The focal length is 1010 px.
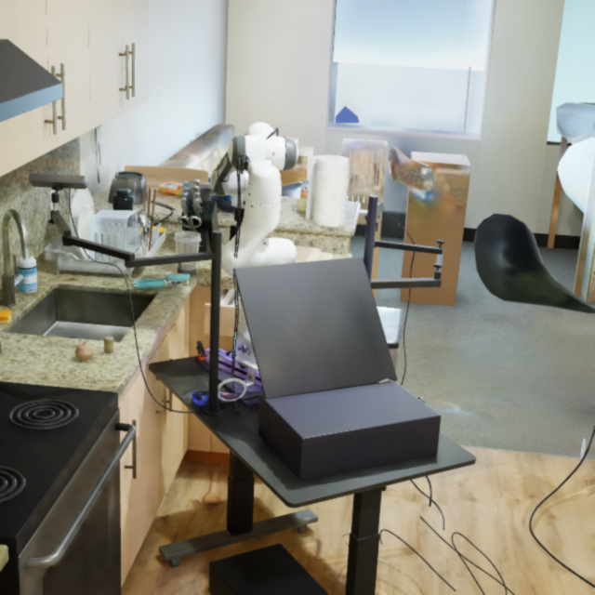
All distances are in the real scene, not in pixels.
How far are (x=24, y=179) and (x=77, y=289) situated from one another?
441 mm

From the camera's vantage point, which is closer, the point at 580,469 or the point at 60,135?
the point at 60,135

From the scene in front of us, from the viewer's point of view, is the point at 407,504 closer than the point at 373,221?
No

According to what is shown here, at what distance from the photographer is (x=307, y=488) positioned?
2604 mm

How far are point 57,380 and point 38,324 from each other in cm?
73.6

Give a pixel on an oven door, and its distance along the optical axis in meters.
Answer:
(92, 512), 2.636 meters

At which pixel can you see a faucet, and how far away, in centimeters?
(7, 292), 344.4 centimeters

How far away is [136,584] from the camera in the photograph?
11.206 ft

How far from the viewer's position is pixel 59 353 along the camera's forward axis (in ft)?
10.113

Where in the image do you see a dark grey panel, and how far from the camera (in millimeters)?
(306, 318), 2958 millimeters

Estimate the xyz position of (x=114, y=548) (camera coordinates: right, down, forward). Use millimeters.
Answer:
(-525, 720, 2900)

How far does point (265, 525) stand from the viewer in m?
3.664

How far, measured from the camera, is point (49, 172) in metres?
3.929

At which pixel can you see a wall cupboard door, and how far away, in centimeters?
[108,47], 355.0 centimeters

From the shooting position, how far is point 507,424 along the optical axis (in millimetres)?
4745

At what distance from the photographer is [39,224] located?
12.674 feet

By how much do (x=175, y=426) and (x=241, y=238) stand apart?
40.43 inches

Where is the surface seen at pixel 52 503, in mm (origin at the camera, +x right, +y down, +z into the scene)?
(-563, 473, 2318)

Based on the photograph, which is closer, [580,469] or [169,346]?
[169,346]

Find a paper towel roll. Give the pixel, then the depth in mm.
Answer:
(324, 195), 4183 mm

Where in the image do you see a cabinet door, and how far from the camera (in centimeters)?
(175,418), 384.1 centimeters

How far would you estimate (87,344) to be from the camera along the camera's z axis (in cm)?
304.0

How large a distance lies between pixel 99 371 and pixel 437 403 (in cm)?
234.9
